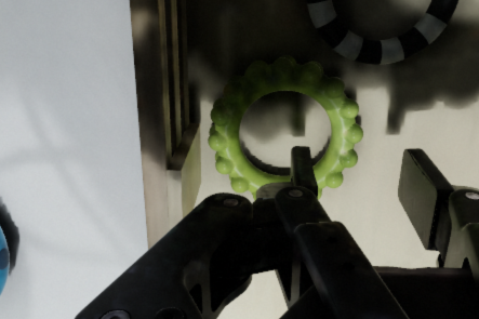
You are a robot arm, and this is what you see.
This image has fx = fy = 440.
> Compared with the jaws, is the lime green ring located at [236, 160] on the left or the right?
Left.
> Compared with the jaws, is the spot at [16, 223] on the left or the right?
Left.
> Compared with the jaws, is the spot at [76, 147] on the left or the right?
Left.
> Project the fingertip-to-lime green ring located at [236, 160] vector onto the approach axis: how long is it?
22 mm.
